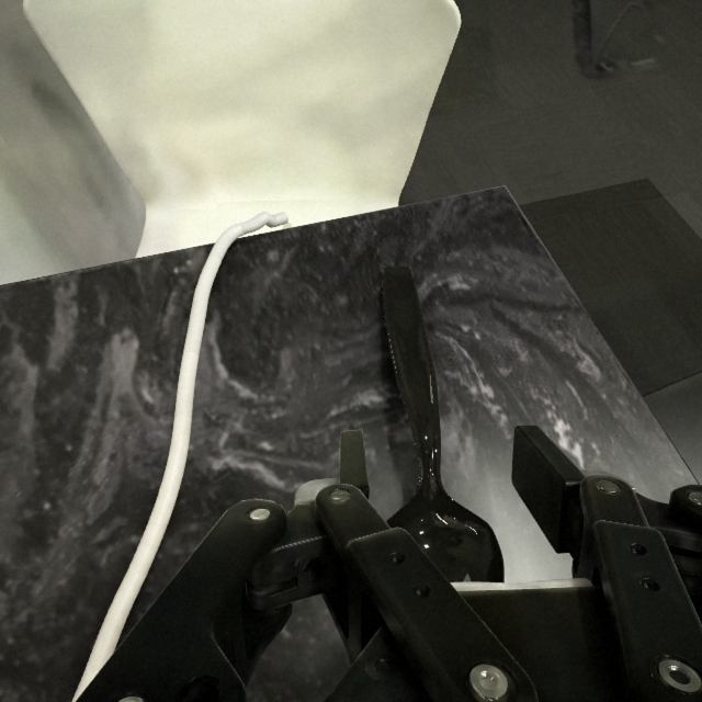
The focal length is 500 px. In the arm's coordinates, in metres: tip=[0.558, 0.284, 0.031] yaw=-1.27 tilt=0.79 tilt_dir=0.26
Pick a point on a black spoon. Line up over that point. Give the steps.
Black spoon: at (443, 522)
Spot straight below the gripper: (402, 508)
Offset right in the picture ~ 0.021 m
Offset up in the picture ~ -0.006 m
Picture right, in the arm's axes = (cos(yaw), sin(yaw)) = (cos(-1.27), sin(-1.27)) = (0.296, -0.955)
Picture up, in the arm's axes = (-sin(yaw), cos(yaw)) = (0.955, 0.296)
Move = offset right * picture right + offset up * picture up = 0.021 * (0.296, -0.955) + (-0.006) * (0.955, 0.296) = (0.000, -0.022) m
Goal = tip + move = (0.558, 0.284) + (0.000, -0.022) = (0.558, 0.262) m
Length of the move = sqrt(0.000**2 + (-0.022)**2) = 0.022 m
Already lined up (within 0.02 m)? 0.022 >= 0.02, so no
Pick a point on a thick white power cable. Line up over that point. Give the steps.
Thick white power cable: at (138, 569)
Spot straight below the gripper: (402, 508)
Offset right in the picture ~ -0.117 m
Offset up in the picture ~ -0.025 m
Picture right, in the arm's axes = (cos(yaw), sin(yaw)) = (cos(-1.27), sin(-1.27)) = (0.296, -0.955)
Picture up, in the arm's axes = (-sin(yaw), cos(yaw)) = (0.955, 0.296)
Move = offset right * picture right + offset up * picture up = -0.117 * (0.296, -0.955) + (-0.025) * (0.955, 0.296) = (-0.059, 0.104) m
Goal = tip + move = (0.558, 0.284) + (-0.059, 0.104) = (0.499, 0.388) m
Length of the move = sqrt((-0.059)**2 + 0.104**2) = 0.120 m
Already lined up (within 0.02 m)? 0.120 >= 0.02, so no
